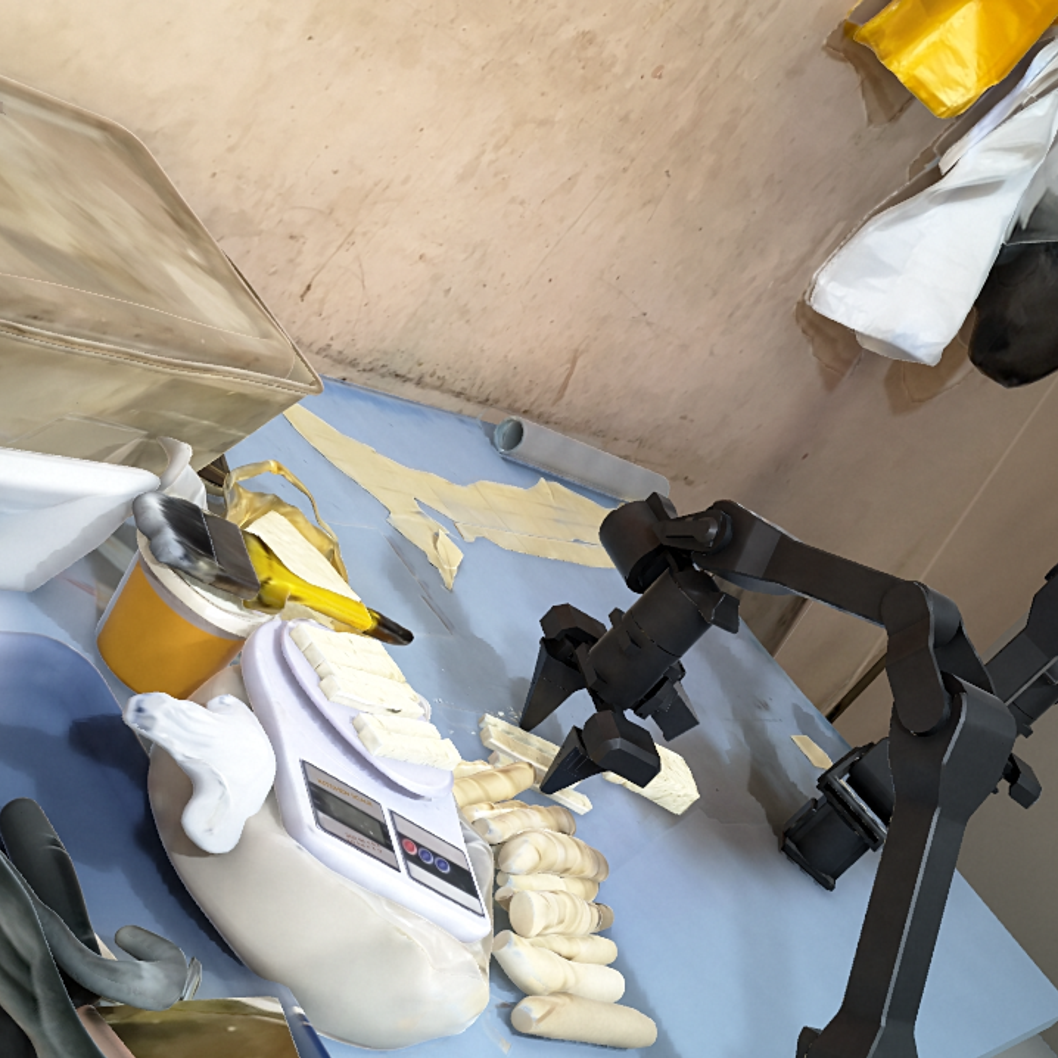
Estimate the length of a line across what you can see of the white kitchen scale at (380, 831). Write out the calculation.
Physical span ~ 22.6 cm
Opposite edges: (243, 649), (482, 938)
Span in pixels = sqrt((482 - 243)**2 + (938 - 649)**2) = 375 px
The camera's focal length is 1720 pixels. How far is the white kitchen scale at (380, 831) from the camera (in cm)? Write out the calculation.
Distance from the camera = focal length * physical span / span in pixels = 1720 * 22.6 / 375 = 103.7 cm
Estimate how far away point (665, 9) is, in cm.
166.7
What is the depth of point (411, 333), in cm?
182.5
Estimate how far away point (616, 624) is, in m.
1.372
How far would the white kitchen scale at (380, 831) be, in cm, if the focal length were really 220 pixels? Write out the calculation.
Distance from the camera = focal length * physical span / span in pixels = 220 * 22.6 / 375 = 13.3 cm
